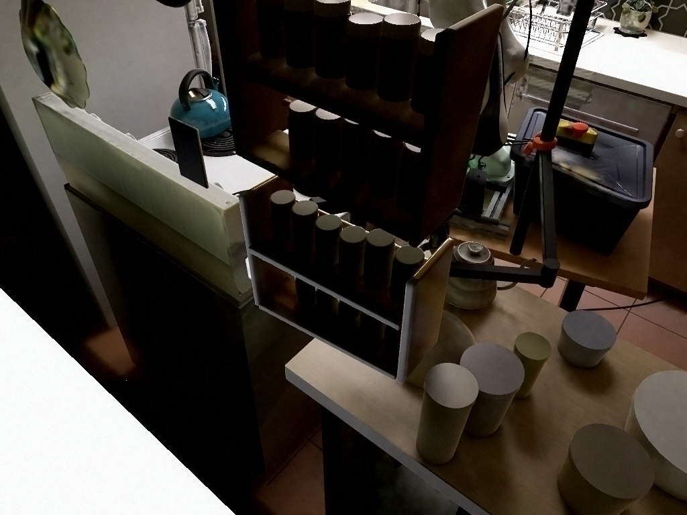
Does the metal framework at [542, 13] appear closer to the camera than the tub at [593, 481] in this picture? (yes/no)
no
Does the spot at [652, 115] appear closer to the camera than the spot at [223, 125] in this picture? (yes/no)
no
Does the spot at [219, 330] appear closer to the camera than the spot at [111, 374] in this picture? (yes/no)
yes
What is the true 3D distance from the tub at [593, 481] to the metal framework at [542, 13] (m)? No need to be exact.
The distance is about 2.3 metres.
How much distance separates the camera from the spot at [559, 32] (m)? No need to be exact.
2.2 metres, roughly.
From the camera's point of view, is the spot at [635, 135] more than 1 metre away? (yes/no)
yes
